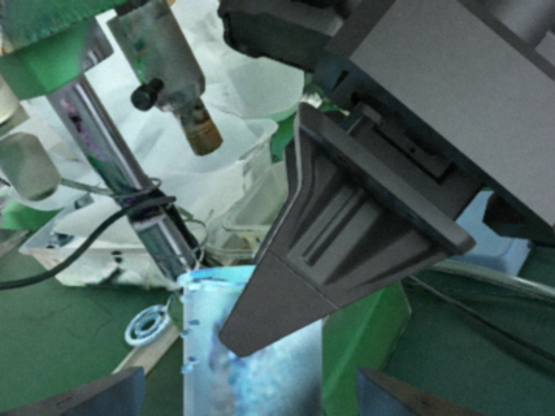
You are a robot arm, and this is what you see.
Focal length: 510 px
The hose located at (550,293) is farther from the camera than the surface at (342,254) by 14.8 cm.
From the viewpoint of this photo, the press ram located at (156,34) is 26.5 cm away.
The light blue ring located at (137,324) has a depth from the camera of 52.6 cm.
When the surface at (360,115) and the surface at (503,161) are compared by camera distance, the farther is the surface at (360,115).
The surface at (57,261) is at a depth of 63.9 cm.
